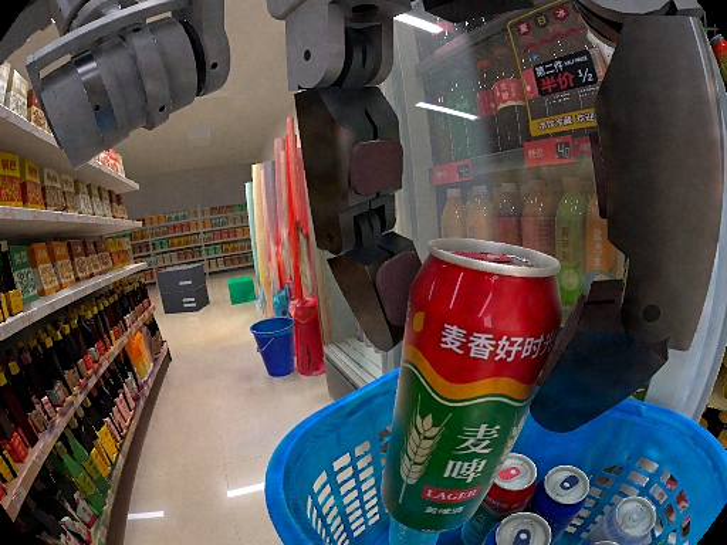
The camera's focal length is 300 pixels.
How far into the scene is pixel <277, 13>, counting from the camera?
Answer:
9 centimeters
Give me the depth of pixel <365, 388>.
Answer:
31 centimeters
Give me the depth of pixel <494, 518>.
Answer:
23 centimeters
